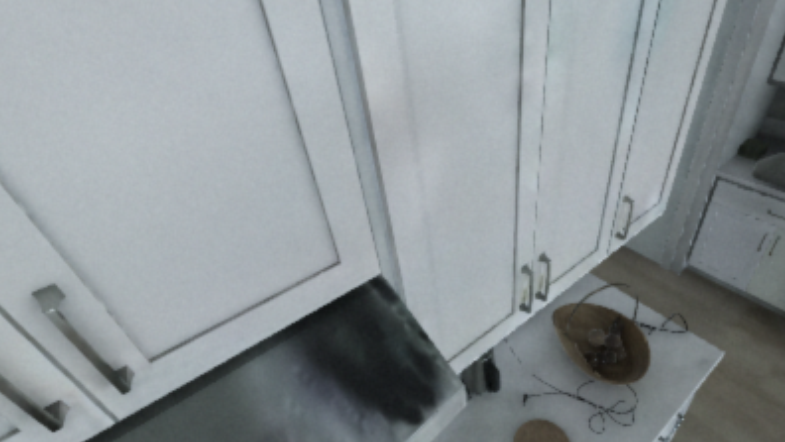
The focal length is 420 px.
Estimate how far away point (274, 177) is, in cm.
50.8
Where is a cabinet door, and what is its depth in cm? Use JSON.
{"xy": [48, 151], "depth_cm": 36.6}
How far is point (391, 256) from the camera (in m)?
0.71
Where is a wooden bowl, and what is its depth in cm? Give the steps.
Pixel: (579, 326)
Edge pixels: (569, 358), (637, 325)
Apparent size = √((637 - 569)² + (358 - 325)²) = 76 px
Real size ≈ 29.3 cm
Distance = focal length · real size / apparent size = 420 · 29.3 / 76 = 161.9 cm
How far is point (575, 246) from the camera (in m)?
1.14
